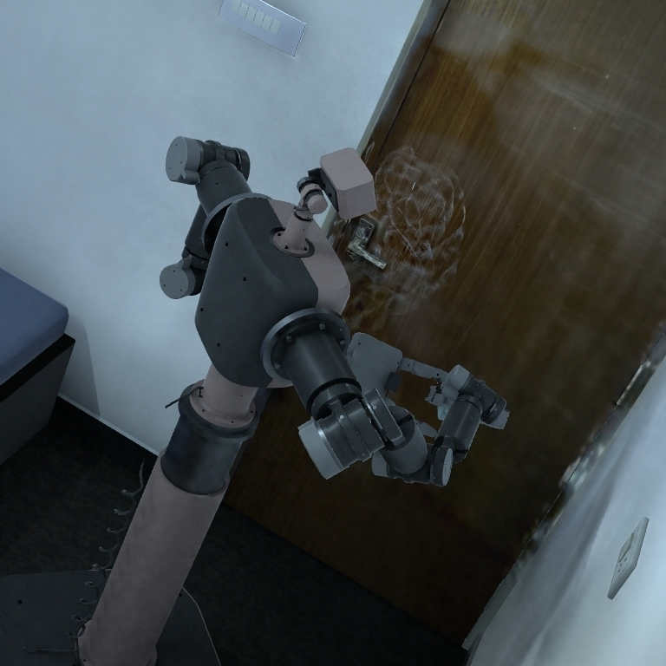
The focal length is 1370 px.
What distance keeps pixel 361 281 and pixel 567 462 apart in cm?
70.9

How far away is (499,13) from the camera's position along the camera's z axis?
309.4cm

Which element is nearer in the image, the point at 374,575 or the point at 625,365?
the point at 625,365

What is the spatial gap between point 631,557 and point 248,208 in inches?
36.62

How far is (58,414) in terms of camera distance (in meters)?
4.001

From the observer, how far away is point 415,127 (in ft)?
10.792

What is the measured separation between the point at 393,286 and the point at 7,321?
3.341 feet

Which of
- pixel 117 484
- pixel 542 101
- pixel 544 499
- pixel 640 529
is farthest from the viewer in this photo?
pixel 117 484

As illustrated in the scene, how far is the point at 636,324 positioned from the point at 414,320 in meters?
0.568

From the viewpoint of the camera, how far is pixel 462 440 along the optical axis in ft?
8.328

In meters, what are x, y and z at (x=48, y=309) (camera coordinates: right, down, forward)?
(-0.768, -0.065, 3.699)

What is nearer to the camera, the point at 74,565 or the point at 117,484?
the point at 74,565

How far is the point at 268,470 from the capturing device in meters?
3.910

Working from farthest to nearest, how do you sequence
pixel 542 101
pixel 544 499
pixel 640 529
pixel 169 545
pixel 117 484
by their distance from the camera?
pixel 117 484
pixel 544 499
pixel 542 101
pixel 169 545
pixel 640 529

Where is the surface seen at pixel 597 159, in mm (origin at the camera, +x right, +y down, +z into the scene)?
(609, -401, 3155)

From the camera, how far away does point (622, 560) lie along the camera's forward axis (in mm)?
2309

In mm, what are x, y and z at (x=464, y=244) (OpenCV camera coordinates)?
(324, -219, 3373)

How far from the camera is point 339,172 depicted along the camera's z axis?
2428 mm

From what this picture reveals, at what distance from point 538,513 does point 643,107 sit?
1149 mm

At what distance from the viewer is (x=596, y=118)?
10.218 feet

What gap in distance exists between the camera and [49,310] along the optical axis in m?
3.695

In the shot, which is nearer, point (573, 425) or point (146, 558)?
point (146, 558)

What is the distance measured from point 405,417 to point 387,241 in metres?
1.152
